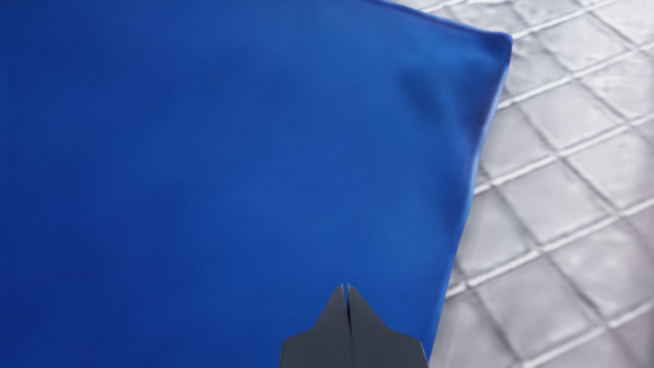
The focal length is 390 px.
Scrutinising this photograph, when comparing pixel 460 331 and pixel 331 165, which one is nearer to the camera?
pixel 460 331

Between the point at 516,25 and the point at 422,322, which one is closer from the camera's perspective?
the point at 422,322

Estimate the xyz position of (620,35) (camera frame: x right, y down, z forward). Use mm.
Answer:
(163, -82, 215)

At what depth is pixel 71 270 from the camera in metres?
0.161

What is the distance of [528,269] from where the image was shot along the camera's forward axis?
0.547ft

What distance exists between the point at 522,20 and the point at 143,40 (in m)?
0.210

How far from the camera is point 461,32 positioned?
0.210 metres

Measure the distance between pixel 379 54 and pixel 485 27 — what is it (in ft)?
0.217

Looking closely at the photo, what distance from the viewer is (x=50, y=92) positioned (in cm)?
19.5

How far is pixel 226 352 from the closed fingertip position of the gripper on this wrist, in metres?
0.068

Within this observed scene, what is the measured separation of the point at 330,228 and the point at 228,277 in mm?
47

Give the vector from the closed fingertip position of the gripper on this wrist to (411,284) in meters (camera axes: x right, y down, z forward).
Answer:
(0.030, 0.011, 0.050)

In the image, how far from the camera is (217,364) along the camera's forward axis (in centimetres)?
14.8

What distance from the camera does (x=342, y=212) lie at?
171 mm

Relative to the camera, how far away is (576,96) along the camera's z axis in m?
0.200

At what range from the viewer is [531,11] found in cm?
22.2

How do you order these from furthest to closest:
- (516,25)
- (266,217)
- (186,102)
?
(516,25)
(186,102)
(266,217)

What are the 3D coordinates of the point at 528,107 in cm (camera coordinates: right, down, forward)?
(10.3, -3.9, 19.8)

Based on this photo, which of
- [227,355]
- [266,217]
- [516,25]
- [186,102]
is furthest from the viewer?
[516,25]

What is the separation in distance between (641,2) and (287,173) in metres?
0.228

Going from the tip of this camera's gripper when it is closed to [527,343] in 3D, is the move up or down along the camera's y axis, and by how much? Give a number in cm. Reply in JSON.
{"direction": "down", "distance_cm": 3.4}

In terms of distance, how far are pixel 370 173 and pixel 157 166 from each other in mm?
98

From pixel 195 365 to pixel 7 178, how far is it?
0.405 ft

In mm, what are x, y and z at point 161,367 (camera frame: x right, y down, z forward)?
(-63, 70, 148)

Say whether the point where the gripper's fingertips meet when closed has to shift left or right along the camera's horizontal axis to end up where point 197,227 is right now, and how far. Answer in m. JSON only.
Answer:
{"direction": "left", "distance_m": 0.060}

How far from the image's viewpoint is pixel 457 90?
18.9cm
